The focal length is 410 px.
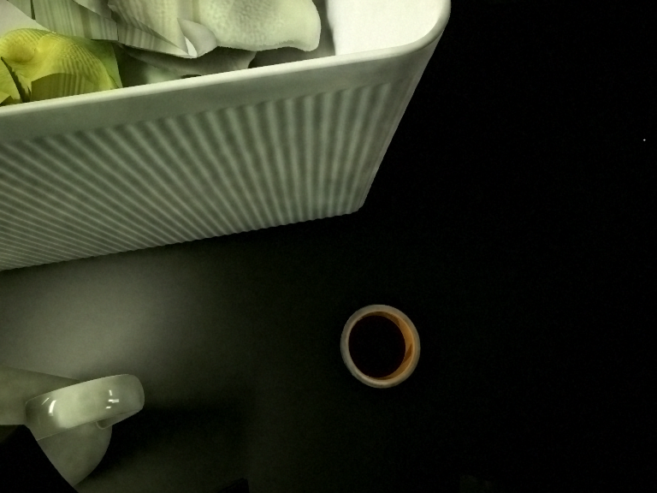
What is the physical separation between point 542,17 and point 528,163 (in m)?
0.135

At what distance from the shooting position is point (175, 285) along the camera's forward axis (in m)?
0.270

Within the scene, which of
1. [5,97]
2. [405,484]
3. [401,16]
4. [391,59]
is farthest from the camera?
[405,484]

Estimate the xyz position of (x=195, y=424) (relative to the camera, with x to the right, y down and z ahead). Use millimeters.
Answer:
(-80, 106, 244)

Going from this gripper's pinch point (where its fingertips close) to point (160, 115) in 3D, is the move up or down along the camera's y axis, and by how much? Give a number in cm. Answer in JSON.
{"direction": "up", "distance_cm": 12.8}

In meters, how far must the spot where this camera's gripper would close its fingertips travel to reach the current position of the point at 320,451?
0.100

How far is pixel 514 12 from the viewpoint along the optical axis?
0.333 metres

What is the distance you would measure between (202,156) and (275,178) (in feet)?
0.140

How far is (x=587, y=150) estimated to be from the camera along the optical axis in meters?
0.294

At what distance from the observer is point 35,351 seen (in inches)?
10.20

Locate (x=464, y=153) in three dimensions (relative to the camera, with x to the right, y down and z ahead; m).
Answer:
(0.099, -0.067, 0.295)

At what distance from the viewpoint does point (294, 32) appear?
0.952 ft

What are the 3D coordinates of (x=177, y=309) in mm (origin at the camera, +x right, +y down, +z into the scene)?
(-98, 41, 265)

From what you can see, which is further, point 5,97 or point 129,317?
point 129,317

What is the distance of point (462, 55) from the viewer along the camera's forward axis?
321 mm

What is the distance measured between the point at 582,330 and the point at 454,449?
4.31 inches

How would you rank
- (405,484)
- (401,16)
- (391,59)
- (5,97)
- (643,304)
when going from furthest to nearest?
(643,304)
(405,484)
(5,97)
(401,16)
(391,59)

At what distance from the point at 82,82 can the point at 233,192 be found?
0.351 ft

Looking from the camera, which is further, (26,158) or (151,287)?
(151,287)

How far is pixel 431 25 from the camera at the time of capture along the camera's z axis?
0.137 metres

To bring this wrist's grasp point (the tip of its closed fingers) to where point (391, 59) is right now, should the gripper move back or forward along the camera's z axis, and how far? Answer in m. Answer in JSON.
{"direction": "back", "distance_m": 0.021}

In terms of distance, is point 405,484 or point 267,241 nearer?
point 405,484

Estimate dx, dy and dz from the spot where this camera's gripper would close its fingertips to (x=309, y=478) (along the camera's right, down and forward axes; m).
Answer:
(-0.020, 0.048, 0.089)

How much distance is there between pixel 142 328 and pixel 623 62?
0.402 m

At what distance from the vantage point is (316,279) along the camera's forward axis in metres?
0.270

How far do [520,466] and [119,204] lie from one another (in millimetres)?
259

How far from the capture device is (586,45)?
322 millimetres
